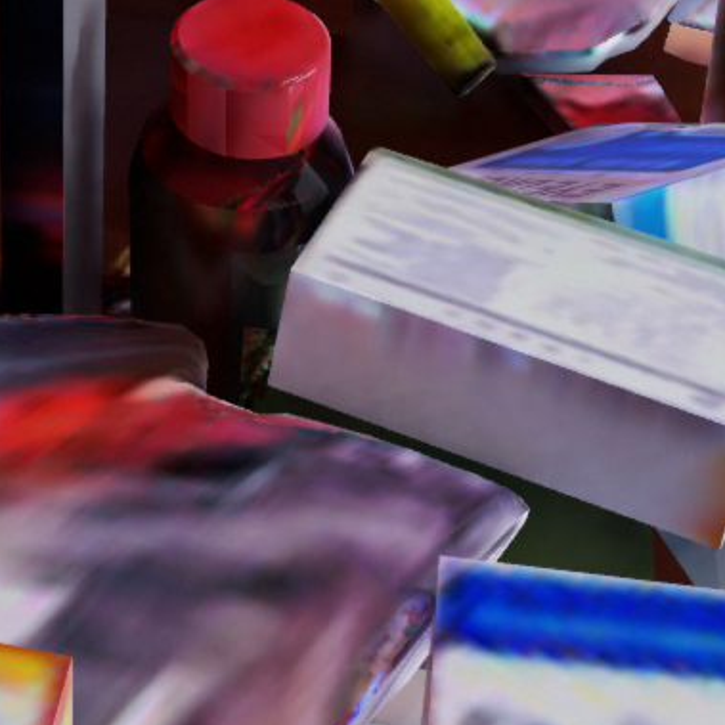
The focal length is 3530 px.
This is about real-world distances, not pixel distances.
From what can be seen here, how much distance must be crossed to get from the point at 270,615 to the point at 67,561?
0.037 metres

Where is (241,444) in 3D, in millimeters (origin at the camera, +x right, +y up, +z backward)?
(-20, -14, -595)

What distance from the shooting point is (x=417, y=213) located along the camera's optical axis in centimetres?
62.9

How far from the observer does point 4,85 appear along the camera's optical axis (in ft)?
2.083

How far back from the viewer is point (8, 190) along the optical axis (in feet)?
2.135

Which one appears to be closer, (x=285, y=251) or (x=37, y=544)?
(x=37, y=544)

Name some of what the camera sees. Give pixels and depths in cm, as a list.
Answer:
- thin black slab (35, 16): 62.4 cm

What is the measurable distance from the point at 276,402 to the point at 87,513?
6.2 cm

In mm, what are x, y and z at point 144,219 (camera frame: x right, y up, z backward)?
(-41, 27, -658)

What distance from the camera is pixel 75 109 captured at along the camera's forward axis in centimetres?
65.4

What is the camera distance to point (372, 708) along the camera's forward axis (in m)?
0.574

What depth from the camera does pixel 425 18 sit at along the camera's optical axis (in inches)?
30.83

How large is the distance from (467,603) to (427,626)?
0.015 meters

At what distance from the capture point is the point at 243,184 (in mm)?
647

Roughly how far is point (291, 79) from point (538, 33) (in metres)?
0.160

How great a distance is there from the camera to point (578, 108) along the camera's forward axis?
783 millimetres

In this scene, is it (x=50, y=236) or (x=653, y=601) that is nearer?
(x=653, y=601)

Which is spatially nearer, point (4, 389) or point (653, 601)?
point (653, 601)
